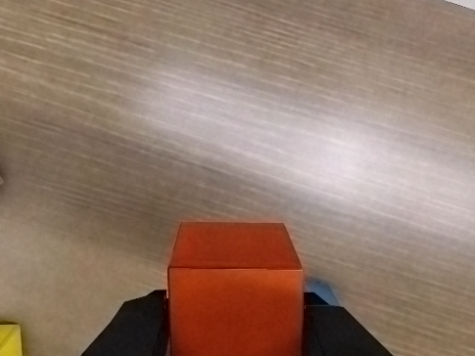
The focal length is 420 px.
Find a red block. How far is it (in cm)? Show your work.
Location: (238, 268)
Opposite edges: (169, 334), (302, 334)
Size in pixels = 302 - 169 = 133 px
Actual size ~ 2.9 cm
Depth = focal length * actual size / size in pixels = 420 * 2.9 / 133 = 9.2 cm
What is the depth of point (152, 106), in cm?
20.0
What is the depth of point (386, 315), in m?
0.21
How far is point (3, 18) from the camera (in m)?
0.20
